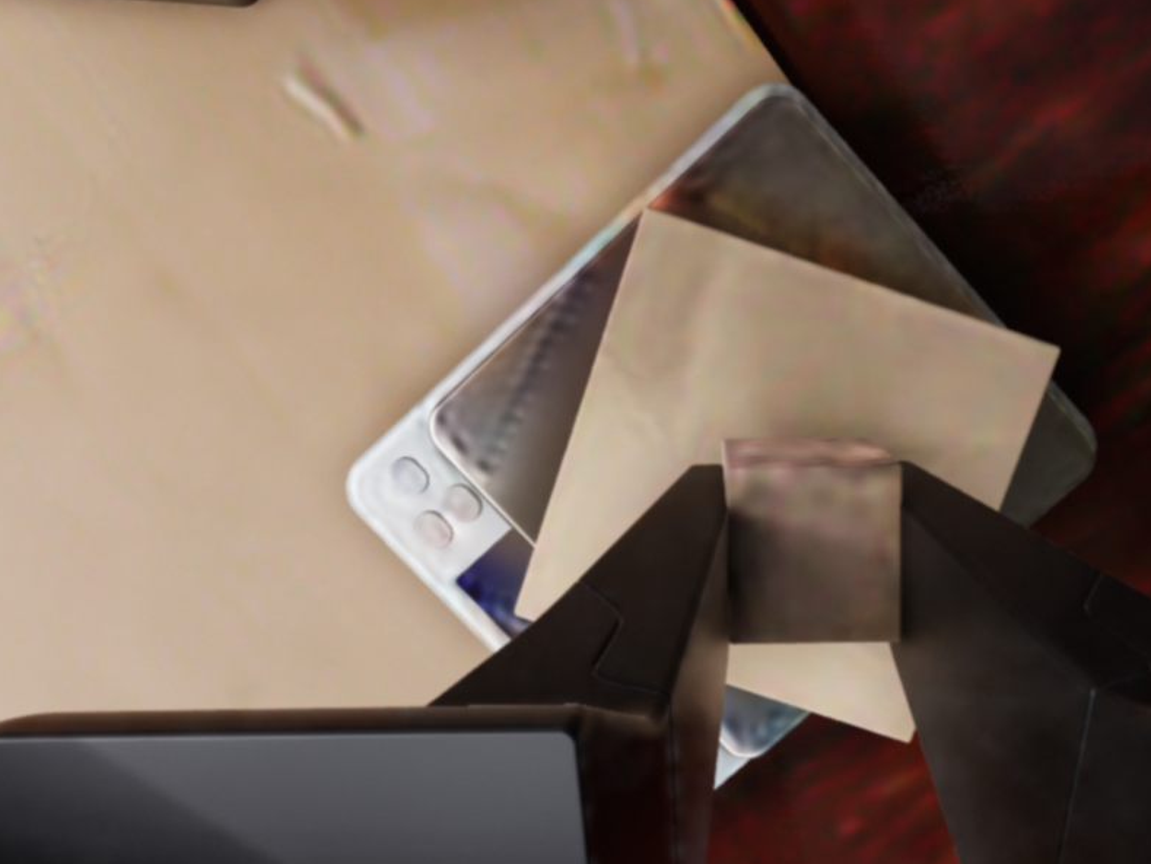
Need depth of the tiny wooden block at (829, 496) from the camera. Give it in cm. Format: JSON
=> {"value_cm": 9.4}
how wide the tiny wooden block at (829, 496) is? Give it in cm. Format: JSON
=> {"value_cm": 1.8}
